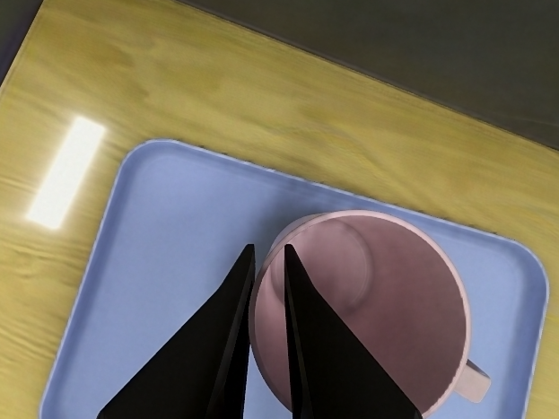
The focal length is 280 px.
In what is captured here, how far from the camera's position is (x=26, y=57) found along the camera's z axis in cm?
21.1

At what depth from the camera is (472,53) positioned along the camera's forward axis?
13.3cm

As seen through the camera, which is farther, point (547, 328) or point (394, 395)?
point (547, 328)

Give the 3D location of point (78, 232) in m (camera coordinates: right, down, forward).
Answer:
(-0.151, 0.016, 0.207)

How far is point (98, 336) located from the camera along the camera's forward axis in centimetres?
20.1

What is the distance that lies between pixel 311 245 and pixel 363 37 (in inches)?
5.42

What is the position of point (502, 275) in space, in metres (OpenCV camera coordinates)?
(0.161, 0.047, 0.204)

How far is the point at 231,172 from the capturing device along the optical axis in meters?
0.205

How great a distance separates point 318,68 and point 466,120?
12.1 centimetres

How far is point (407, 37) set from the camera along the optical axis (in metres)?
0.144

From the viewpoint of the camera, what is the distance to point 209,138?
0.210 metres

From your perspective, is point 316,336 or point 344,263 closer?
point 316,336

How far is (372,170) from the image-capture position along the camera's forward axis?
210 mm

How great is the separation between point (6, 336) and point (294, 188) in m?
0.236

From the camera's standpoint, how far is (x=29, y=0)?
205 mm

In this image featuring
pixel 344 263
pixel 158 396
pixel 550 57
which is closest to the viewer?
pixel 158 396

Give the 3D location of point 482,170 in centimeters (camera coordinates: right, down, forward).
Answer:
(15.4, -3.0, 21.0)

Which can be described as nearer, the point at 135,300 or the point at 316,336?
the point at 316,336

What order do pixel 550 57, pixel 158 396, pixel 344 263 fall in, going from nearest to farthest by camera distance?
pixel 158 396, pixel 550 57, pixel 344 263

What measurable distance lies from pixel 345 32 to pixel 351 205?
0.375 feet

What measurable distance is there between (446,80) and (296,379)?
18.7 centimetres

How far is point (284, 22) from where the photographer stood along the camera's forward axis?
0.609 ft

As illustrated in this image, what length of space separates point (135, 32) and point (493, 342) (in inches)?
13.99
